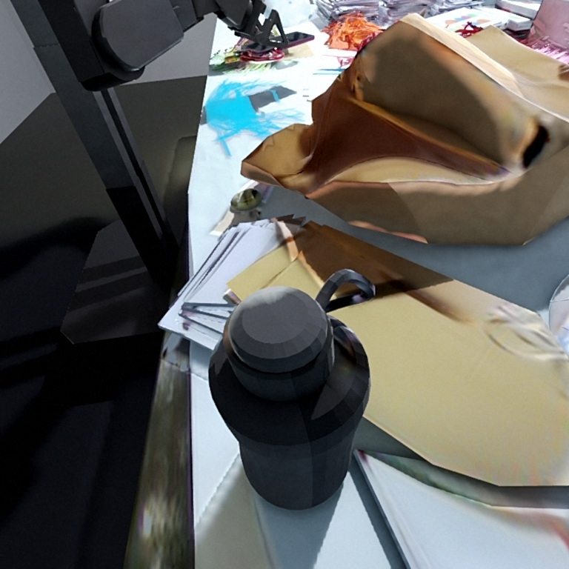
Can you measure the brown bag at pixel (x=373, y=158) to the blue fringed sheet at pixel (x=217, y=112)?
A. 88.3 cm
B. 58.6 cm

B

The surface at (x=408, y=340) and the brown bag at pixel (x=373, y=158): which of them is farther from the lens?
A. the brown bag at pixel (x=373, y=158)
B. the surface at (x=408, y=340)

A

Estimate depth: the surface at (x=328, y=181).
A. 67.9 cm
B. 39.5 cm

B

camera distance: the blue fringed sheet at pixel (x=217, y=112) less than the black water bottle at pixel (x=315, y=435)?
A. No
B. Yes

A

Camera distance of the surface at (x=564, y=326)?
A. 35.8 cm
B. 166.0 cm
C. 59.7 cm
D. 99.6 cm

A

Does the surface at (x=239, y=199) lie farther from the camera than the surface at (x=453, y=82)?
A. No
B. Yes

B

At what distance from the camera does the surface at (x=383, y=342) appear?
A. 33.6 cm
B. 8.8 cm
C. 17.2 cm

A

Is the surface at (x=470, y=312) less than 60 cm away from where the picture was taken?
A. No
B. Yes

B

